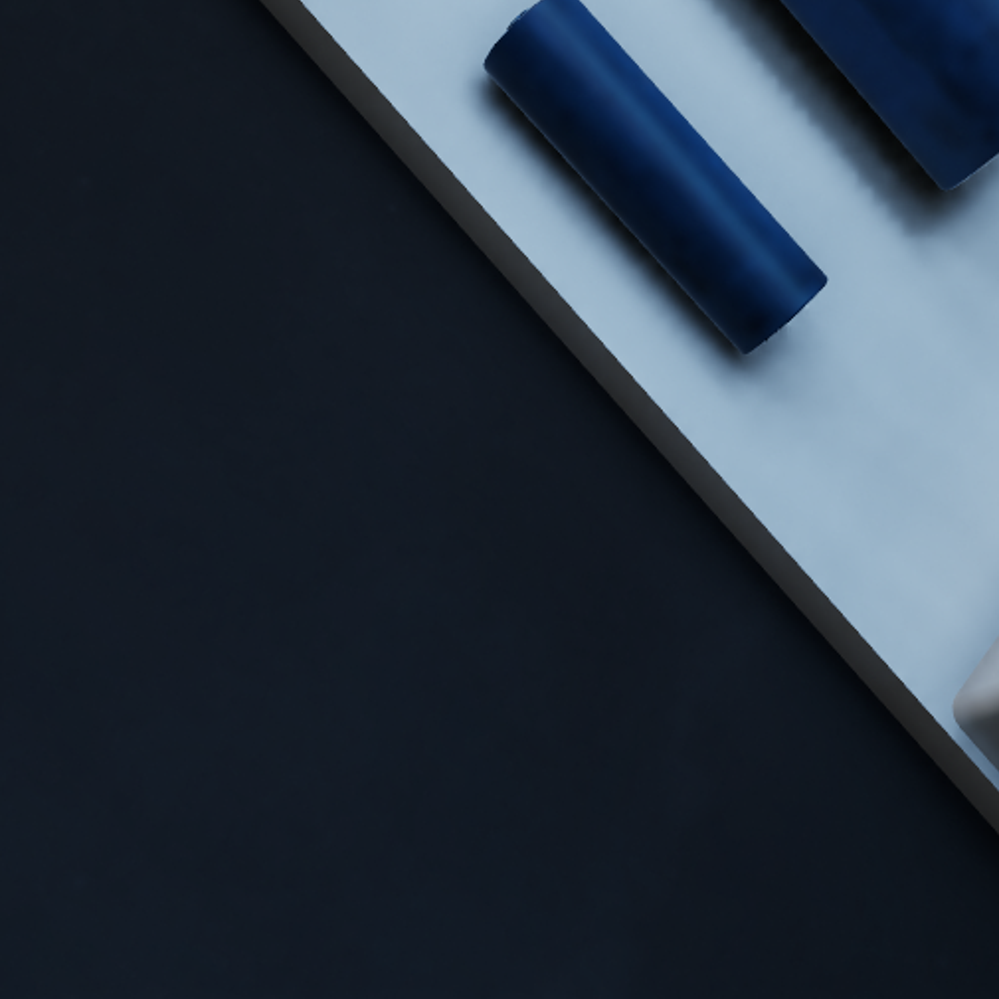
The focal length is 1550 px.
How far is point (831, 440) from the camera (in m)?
0.205
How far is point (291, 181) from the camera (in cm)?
18.7
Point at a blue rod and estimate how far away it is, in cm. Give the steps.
Pixel: (723, 279)
Opposite edges: (516, 17), (789, 320)
Span in pixels = √((789 − 516)² + (320 − 17)²) = 408 px
Physical span ≈ 5.0 cm
Depth = focal length × physical span / span in pixels = 1550 × 5.0 / 408 = 19.0 cm
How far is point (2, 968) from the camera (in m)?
0.142
